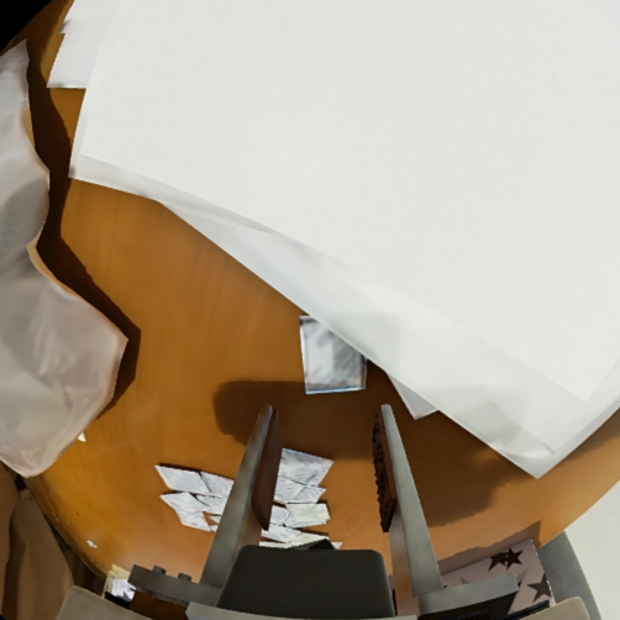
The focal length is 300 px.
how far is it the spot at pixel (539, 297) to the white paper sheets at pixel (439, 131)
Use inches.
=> About 3.0in
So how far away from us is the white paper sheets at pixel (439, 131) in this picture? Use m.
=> About 0.081m
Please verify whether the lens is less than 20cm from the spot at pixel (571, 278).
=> Yes
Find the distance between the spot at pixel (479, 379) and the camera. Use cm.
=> About 12.6cm
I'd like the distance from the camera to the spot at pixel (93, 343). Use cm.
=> About 12.2cm
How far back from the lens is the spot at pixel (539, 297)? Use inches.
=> About 3.9in
